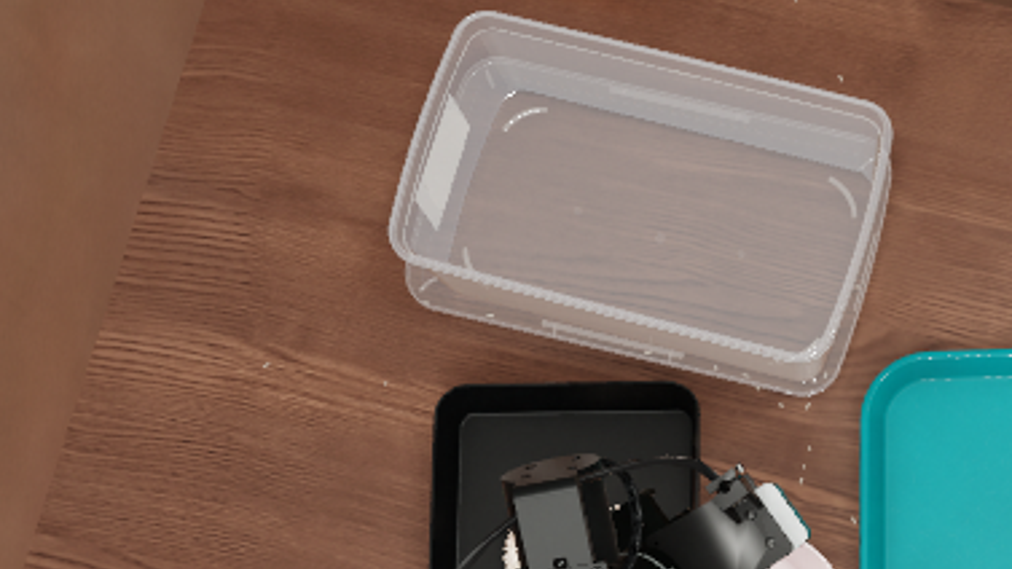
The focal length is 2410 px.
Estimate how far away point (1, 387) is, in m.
1.624
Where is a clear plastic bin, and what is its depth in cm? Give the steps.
Position in the image: (626, 135)
Edges: (413, 136), (865, 249)
Size in the image = √((865 − 413)² + (249 − 136)²) = 466 px
Actual size ≈ 32.3 cm
Distance = focal length × actual size ÷ size in the image = 2410 × 32.3 ÷ 466 = 167.0 cm
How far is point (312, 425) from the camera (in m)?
1.723
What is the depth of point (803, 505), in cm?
167.7
